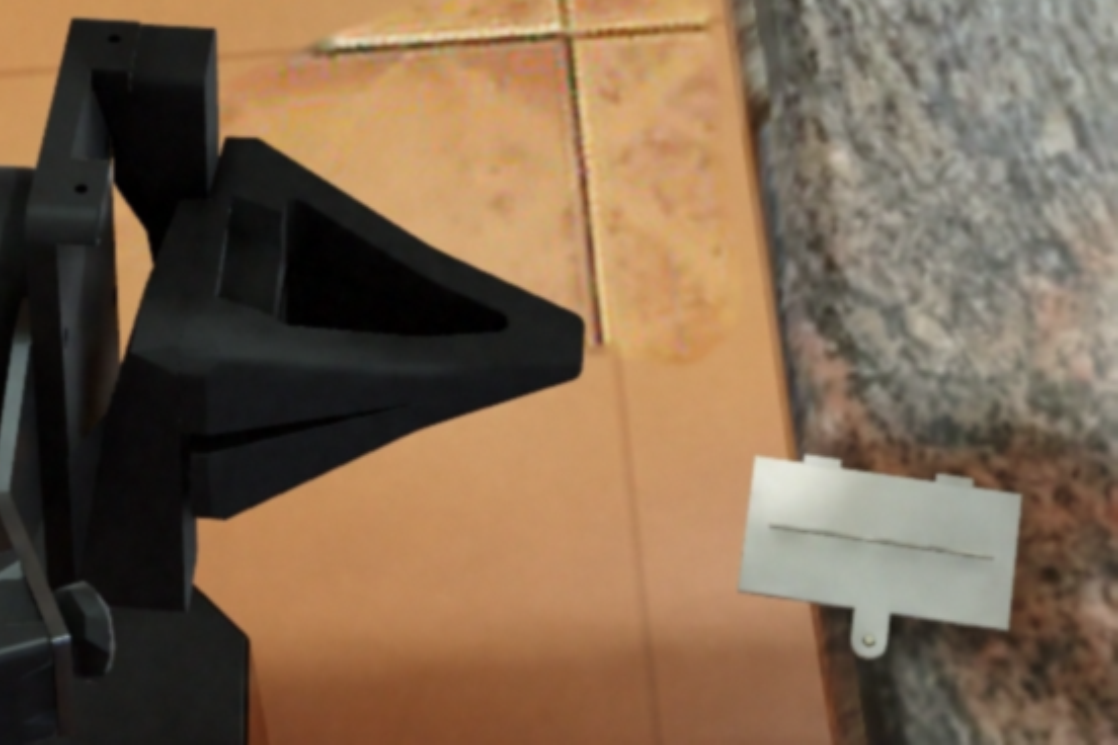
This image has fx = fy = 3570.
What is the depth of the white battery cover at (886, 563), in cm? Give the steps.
Physical size: about 5.7 cm
Endpoints: (743, 544), (1012, 580)
Size in the image = sqrt((1012 - 743)^2 + (580 - 544)^2) = 271 px
Depth = focal length * physical size / size in the image = 3570 * 5.7 / 271 = 75.1 cm
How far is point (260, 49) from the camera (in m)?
1.813
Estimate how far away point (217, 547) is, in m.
1.700
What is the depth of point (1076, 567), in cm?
76.0
